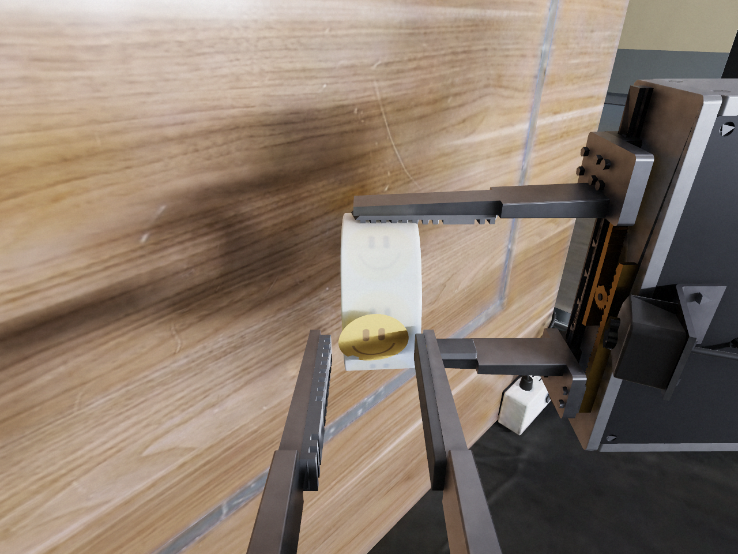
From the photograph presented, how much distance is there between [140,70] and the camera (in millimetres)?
219

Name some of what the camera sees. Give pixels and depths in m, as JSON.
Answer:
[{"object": "yellow smiley sticker", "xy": [356, 336], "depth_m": 0.162}]

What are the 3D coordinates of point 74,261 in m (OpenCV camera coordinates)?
(-0.147, -0.008, 0.227)

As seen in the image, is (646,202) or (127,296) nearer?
(646,202)

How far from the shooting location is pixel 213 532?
37.1 cm

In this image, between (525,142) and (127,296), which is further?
(525,142)

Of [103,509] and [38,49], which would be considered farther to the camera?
[103,509]

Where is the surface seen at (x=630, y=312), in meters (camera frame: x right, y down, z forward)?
(0.091, 0.012, 0.159)

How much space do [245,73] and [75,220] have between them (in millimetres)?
120

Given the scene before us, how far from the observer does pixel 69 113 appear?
8.07 inches

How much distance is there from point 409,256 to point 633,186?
0.080 metres

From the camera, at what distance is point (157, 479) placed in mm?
312

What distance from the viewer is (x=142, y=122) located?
228mm

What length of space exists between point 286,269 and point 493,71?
0.278 m

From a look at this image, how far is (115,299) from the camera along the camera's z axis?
0.249m

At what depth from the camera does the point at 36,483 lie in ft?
0.827

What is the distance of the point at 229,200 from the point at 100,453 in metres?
0.170

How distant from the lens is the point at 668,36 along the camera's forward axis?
57.78 inches
